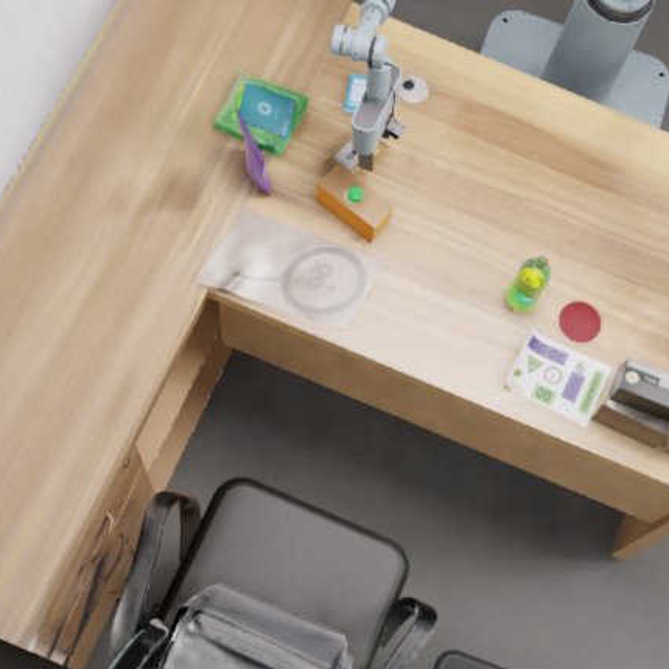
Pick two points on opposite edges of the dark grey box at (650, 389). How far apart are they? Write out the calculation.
Real span ≈ 9.3 cm
Endpoints: (643, 412), (658, 368)
Span in pixels = √((658 − 643)² + (412 − 368)²) = 46 px
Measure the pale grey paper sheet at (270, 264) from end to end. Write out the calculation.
Real span ≈ 31.1 cm
Endpoints: (219, 244), (363, 300)
Span in pixels = √((363 − 219)² + (300 − 244)²) = 155 px
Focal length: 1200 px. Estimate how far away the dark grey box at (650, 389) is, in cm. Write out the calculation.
Distance from the camera = focal length × real span ÷ span in pixels = 1200 × 9.3 ÷ 46 = 242.6 cm
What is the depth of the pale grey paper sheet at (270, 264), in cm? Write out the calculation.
Distance from the camera = focal length × real span ÷ span in pixels = 1200 × 31.1 ÷ 155 = 240.8 cm
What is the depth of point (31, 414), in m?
2.27
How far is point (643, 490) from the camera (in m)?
2.60
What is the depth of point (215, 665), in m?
2.08
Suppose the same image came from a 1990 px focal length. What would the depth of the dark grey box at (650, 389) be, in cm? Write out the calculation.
Distance from the camera = focal length × real span ÷ span in pixels = 1990 × 9.3 ÷ 46 = 402.3 cm
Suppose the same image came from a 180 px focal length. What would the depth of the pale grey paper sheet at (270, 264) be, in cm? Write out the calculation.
Distance from the camera = focal length × real span ÷ span in pixels = 180 × 31.1 ÷ 155 = 36.1 cm
